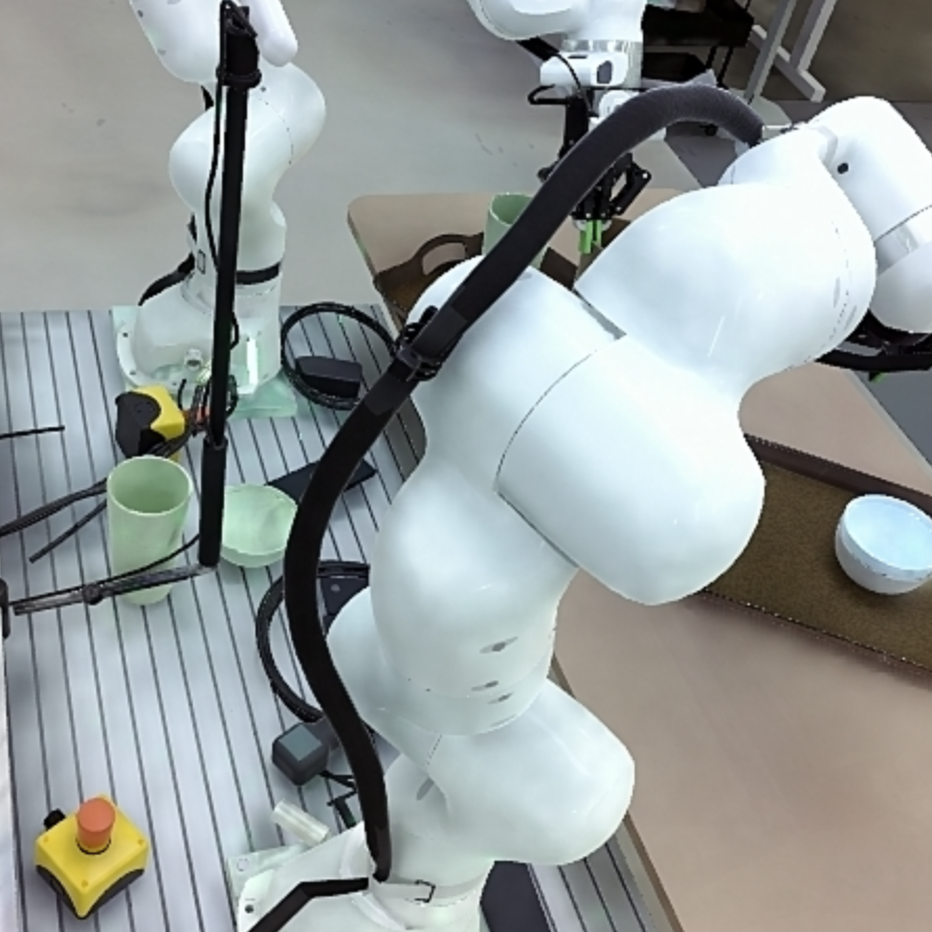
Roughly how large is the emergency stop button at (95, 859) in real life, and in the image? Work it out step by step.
Physical size: about 9.9 cm
Opposite edges: (52, 810), (121, 889)
Size in the image = sqrt((121 - 52)^2 + (889 - 810)^2) = 105 px
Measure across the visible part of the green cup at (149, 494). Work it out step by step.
Physical size: about 11.3 cm
Opposite edges: (149, 457), (149, 562)
Size in the image = 562 - 457 = 105 px
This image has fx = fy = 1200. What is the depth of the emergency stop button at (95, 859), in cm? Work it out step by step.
Distance = focal length * physical size / size in the image = 1200 * 9.9 / 105 = 113.1 cm
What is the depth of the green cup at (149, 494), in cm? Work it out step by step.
Distance = focal length * physical size / size in the image = 1200 * 11.3 / 105 = 129.1 cm
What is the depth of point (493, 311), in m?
0.629
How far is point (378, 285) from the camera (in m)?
1.581
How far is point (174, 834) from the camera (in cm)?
115.4
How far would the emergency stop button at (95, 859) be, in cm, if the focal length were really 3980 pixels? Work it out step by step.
Distance = focal length * physical size / size in the image = 3980 * 9.9 / 105 = 375.3 cm
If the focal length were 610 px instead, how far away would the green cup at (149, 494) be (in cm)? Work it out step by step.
Distance = focal length * physical size / size in the image = 610 * 11.3 / 105 = 65.6 cm
